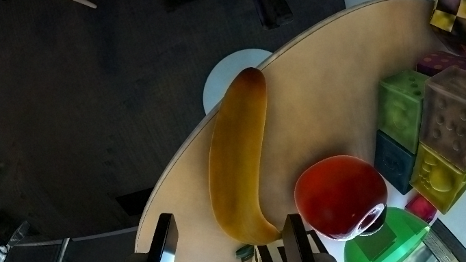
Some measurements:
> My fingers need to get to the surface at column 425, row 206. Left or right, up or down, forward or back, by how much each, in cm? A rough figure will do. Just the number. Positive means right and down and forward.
(+37, +14, +9)
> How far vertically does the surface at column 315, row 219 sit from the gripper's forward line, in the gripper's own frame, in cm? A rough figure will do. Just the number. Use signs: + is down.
+4
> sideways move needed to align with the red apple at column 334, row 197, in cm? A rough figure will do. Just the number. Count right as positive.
+8
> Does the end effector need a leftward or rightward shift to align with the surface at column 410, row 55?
right
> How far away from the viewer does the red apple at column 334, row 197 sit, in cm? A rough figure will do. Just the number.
14
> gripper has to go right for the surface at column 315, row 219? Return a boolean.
True
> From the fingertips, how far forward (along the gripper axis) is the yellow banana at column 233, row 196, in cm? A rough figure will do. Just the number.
2
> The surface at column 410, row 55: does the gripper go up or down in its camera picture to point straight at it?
up
